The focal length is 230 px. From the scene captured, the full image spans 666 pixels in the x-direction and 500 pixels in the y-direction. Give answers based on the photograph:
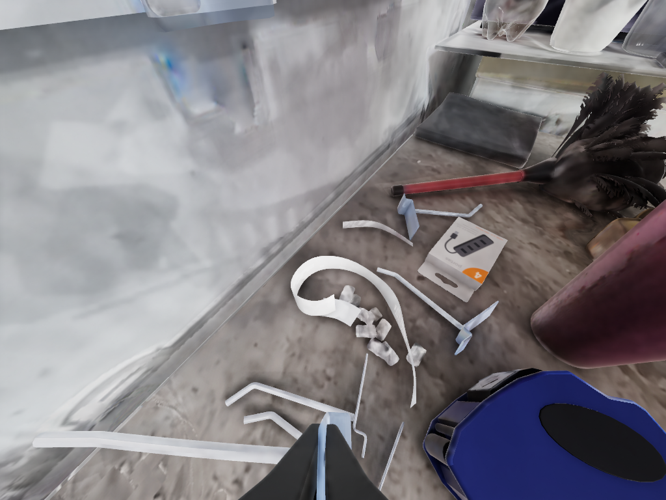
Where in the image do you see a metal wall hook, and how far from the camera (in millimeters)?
(212, 448), 82 millimeters

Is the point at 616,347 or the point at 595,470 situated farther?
the point at 616,347

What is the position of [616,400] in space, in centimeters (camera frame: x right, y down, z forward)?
(16.6, 8.8, 13.5)

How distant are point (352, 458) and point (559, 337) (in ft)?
0.753

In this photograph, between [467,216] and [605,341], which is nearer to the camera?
[605,341]

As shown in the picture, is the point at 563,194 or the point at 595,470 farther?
the point at 563,194

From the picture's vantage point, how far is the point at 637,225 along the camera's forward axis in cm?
14.0

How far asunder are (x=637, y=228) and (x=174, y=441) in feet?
0.847

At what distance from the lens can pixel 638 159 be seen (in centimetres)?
27.5

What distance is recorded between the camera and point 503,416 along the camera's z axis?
13.1 cm

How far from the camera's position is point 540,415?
13.0 cm

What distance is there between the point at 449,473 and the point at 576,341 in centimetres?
13.9

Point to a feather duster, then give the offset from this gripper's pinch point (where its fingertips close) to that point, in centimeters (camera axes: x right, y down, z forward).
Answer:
[583, 178], offset (32.8, -15.4, 22.7)

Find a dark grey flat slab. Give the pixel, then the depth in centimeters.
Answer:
(488,133), 42.2 centimeters

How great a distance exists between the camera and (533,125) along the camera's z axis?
0.428 meters

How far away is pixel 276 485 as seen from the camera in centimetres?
3.9

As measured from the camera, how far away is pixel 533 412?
13.2 centimetres

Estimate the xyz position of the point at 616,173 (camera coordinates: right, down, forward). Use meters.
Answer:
(0.343, -0.093, 0.279)

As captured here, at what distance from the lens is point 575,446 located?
123 mm

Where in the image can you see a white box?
(474, 243)

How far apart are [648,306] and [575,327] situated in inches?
1.99
